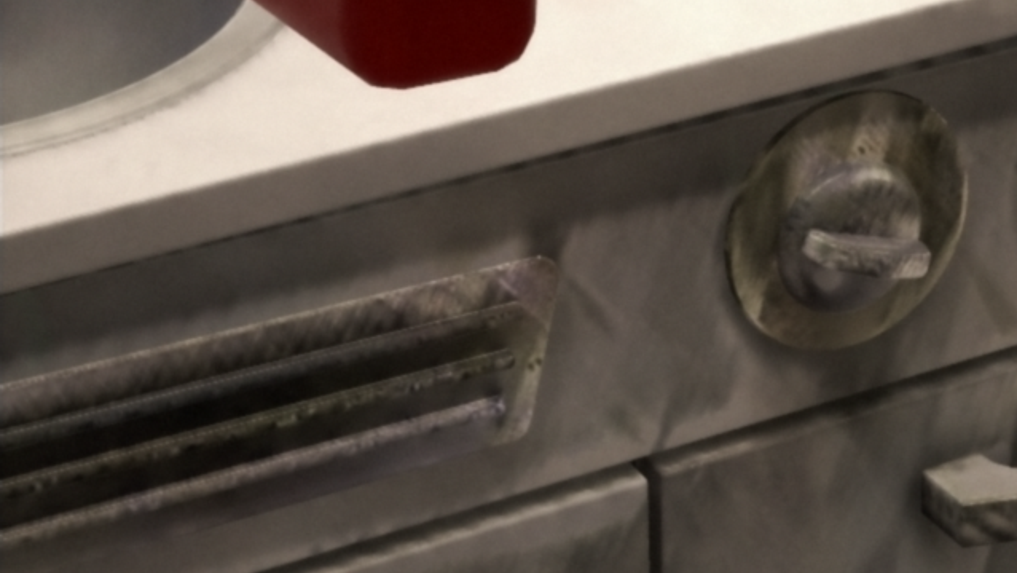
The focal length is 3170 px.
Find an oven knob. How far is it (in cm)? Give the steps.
Location: (880, 222)
Edges: (779, 273), (918, 200)
Span in pixels = √((918 - 779)² + (273 - 200)²) = 157 px
Actual span ≈ 3.4 cm
Distance from the camera = focal length × actual span / span in pixels = 3170 × 3.4 / 157 = 68.6 cm
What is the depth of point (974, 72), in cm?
66.5
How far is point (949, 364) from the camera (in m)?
0.698
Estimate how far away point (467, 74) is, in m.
0.303
